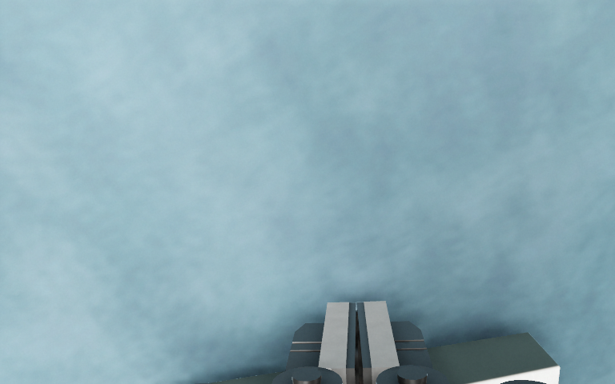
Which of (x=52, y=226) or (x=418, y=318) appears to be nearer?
(x=52, y=226)

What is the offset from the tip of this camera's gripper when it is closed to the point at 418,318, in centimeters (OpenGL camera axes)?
(1.7, 0.4, -1.7)

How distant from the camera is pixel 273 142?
140 mm

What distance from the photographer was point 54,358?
15.4cm

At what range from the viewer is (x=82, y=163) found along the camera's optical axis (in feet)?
0.444

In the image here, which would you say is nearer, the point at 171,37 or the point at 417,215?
the point at 171,37

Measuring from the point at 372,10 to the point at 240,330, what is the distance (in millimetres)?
81

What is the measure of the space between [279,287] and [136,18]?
6.9 centimetres

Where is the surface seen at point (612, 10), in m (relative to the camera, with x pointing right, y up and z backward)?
(0.065, 0.039, -0.140)

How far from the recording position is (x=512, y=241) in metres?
0.161

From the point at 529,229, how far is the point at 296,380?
79mm

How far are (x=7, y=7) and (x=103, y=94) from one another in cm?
2.3

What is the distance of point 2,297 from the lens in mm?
145

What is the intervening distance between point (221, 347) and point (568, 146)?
0.095m

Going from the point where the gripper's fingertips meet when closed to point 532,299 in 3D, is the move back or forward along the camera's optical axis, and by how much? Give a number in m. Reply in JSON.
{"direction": "forward", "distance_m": 0.021}

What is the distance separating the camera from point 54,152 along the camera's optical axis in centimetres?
13.3

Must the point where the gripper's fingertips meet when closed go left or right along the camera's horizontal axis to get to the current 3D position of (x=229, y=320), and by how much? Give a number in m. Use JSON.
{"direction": "left", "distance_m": 0.030}

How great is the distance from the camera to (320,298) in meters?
0.159

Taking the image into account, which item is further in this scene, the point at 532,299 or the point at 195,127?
the point at 532,299

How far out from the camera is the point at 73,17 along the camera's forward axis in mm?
123

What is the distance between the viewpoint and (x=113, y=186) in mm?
139

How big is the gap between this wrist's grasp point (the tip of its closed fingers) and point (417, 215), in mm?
34

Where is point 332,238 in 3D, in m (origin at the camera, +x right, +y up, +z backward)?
(0.006, -0.011, -0.153)

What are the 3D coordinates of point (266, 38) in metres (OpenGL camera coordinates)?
(-0.008, 0.030, -0.131)

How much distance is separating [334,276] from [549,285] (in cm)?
5.7
